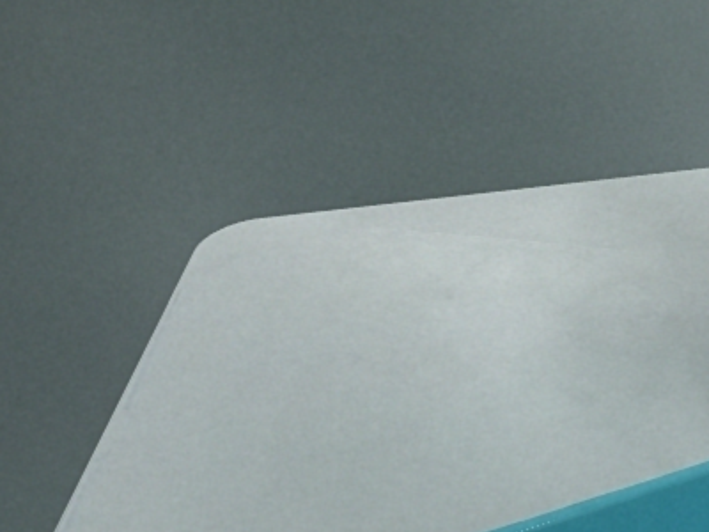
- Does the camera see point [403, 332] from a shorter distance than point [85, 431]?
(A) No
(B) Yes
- (B)
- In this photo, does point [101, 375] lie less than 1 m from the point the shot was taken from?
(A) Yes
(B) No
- (B)
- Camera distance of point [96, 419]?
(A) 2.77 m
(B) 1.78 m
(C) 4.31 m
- (B)
